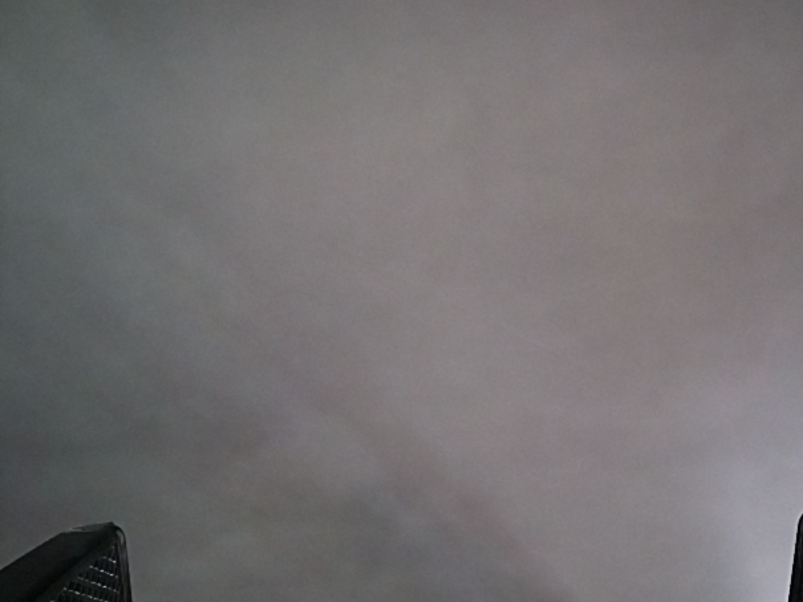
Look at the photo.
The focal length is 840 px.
[INFO] planar TCP move to pixel (8, 60): Left by 7.9 centimeters and up by 6.9 centimeters
[INFO] viewer distance to pixel (8, 60): 14.9 centimeters
